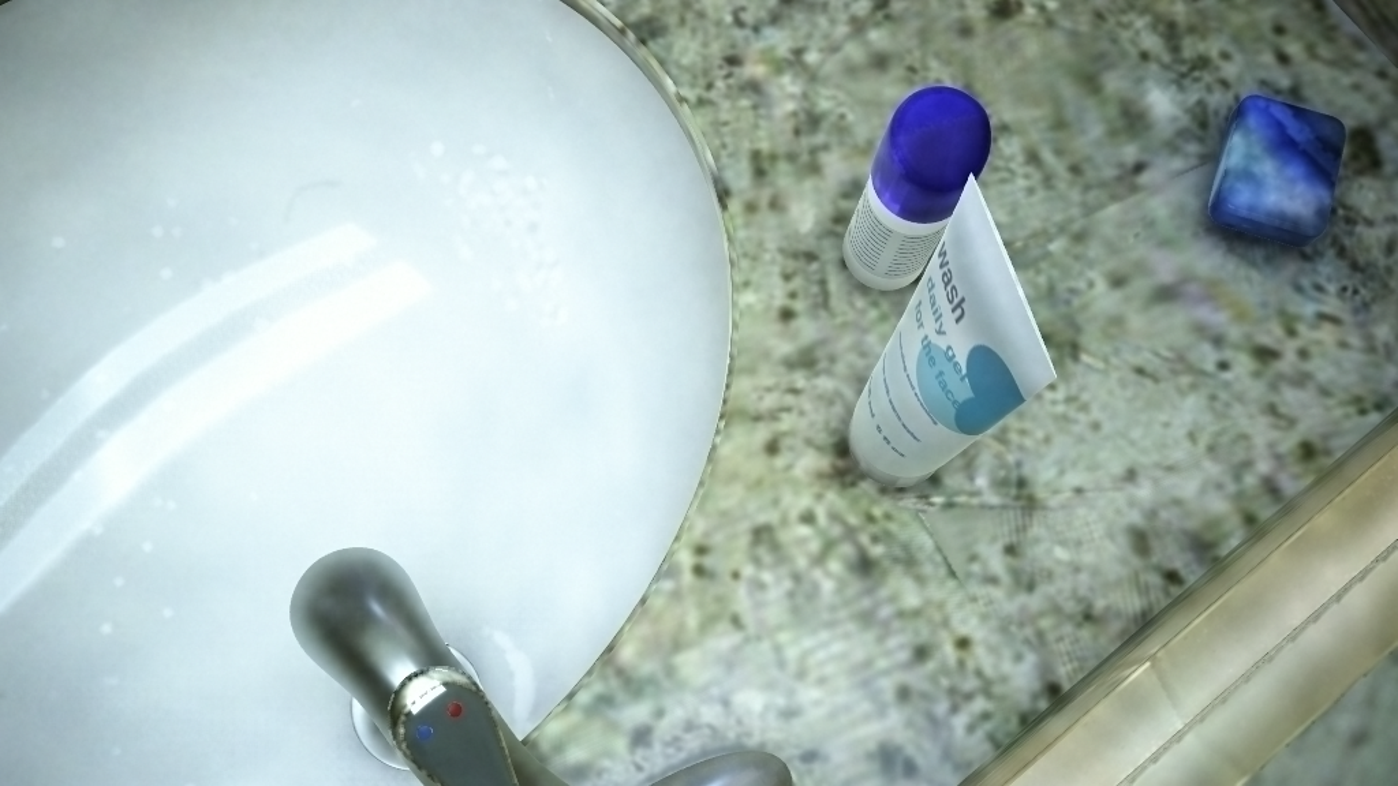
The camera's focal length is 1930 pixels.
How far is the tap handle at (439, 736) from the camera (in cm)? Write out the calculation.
Actual size ≈ 2.8 cm
Opposite edges: (399, 750), (496, 718)
Apparent size = √((496 - 399)² + (750 - 718)²) = 102 px
Distance from the camera = focal length × actual size / apparent size = 1930 × 2.8 / 102 = 53.0 cm
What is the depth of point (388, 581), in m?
0.604
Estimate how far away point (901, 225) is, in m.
0.641
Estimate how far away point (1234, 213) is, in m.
0.711
